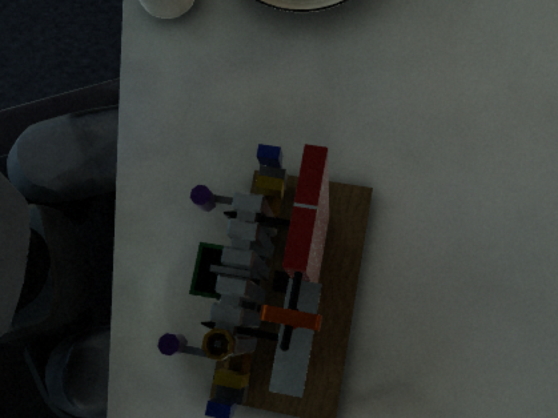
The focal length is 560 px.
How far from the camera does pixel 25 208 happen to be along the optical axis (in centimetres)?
48.6

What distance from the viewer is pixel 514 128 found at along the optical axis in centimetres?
54.9

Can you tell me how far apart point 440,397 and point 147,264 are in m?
0.30

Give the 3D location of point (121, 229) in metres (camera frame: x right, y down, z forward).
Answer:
(-0.159, 0.021, 0.563)

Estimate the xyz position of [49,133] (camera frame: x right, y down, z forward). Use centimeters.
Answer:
(-25.5, -8.4, 62.1)

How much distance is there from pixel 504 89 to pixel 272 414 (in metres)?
0.39

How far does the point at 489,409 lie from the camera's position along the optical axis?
1.623 feet

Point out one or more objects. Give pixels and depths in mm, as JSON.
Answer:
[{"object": "light grey slatted rack", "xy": [248, 297], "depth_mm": 413}]

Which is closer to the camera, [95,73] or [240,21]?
[240,21]

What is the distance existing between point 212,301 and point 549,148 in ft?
1.17

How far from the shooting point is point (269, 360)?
1.665 ft

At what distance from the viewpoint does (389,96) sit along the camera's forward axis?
56.8 centimetres

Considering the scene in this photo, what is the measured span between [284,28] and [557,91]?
0.28 metres

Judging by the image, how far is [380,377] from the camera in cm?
50.9

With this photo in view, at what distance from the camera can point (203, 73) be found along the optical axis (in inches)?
23.32

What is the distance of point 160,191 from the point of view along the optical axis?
56.8cm

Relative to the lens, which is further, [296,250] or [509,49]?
[509,49]

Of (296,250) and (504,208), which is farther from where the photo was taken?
(504,208)
